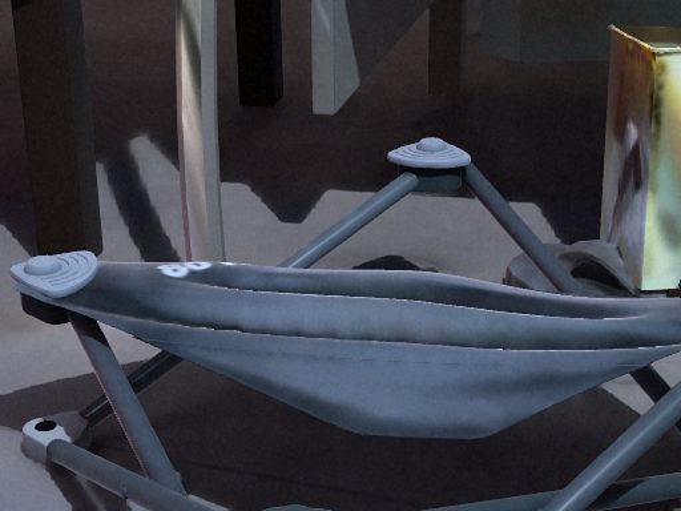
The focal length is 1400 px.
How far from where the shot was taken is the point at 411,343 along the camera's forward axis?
2.641 feet

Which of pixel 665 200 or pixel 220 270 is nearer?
pixel 220 270

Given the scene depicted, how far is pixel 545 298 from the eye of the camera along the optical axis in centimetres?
85.7

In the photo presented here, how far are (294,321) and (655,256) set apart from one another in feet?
1.23

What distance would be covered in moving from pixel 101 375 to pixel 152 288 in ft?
0.22

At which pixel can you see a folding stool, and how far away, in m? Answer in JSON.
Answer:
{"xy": [463, 358], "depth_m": 0.789}

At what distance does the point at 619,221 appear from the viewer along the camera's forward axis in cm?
114.3

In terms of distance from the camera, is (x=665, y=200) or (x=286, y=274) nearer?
(x=286, y=274)

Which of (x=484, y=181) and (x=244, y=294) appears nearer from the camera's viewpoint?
(x=244, y=294)

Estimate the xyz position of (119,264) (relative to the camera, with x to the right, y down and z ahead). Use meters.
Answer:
(-0.143, 0.006, 0.907)

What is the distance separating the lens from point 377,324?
82.9 cm

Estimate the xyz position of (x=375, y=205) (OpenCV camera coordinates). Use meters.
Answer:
(0.026, -0.037, 1.051)

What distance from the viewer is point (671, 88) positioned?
105.1cm

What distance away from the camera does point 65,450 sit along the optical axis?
873 millimetres

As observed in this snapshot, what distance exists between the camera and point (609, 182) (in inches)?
45.78

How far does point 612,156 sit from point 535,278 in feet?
0.40

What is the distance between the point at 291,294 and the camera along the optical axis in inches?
33.63

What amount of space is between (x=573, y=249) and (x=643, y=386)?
236 mm
